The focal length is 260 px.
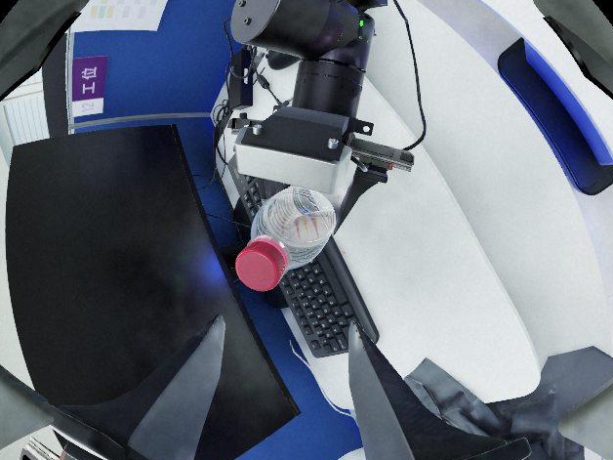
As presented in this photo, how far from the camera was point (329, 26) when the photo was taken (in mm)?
142

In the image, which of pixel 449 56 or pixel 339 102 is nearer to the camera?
pixel 339 102

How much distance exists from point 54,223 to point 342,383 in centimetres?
60.0

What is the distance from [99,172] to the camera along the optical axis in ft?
1.116

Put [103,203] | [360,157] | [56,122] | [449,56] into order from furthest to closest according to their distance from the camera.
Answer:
[56,122] > [103,203] > [449,56] > [360,157]

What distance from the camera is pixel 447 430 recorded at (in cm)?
4.5

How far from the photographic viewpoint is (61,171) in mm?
293

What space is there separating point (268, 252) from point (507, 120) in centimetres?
32.1

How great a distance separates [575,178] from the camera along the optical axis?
48.9cm

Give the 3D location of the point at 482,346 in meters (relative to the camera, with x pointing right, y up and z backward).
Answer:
(0.230, -0.147, -0.260)

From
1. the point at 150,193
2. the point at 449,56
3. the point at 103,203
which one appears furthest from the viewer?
the point at 150,193

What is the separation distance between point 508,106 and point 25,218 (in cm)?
68.4

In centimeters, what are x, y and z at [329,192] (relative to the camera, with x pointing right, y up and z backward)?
(1.4, 2.2, -15.4)

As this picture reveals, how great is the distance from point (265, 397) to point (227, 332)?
0.120 m

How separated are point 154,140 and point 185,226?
0.203 m

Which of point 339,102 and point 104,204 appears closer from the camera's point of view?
point 339,102

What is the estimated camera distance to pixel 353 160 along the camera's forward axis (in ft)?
0.538

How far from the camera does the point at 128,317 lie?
284 mm

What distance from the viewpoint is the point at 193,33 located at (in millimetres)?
462

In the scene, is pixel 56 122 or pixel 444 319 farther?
pixel 56 122

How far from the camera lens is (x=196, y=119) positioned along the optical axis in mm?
724

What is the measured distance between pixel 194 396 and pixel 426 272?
30.9 centimetres

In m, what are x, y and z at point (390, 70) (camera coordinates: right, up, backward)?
(0.127, 0.244, -0.333)
